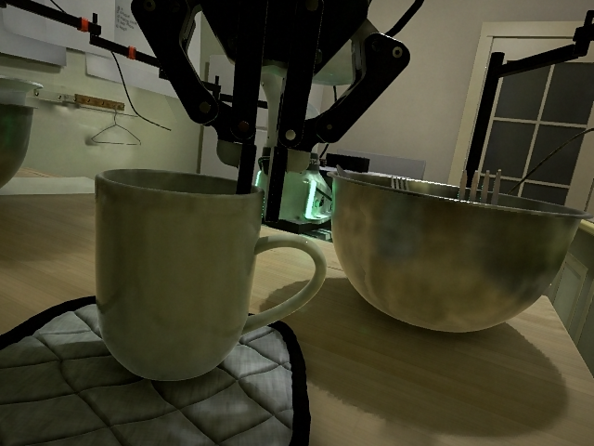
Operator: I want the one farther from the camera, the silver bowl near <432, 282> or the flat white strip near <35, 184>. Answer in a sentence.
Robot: For the silver bowl near <432, 282> versus the flat white strip near <35, 184>, the deeper object is the flat white strip.
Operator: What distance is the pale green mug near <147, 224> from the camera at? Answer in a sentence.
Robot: The range from the camera to the pale green mug near <147, 224> is 15.4 centimeters.
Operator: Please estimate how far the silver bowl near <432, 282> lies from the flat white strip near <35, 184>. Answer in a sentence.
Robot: The vector from the silver bowl near <432, 282> to the flat white strip near <35, 184> has a length of 71.4 centimeters.
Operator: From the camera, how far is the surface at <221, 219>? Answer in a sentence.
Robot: The surface at <221, 219> has a depth from the camera of 16.3 centimeters.
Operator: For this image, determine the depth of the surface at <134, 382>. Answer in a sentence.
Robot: Looking through the camera, the surface at <134, 382> is about 19.0 centimeters away.
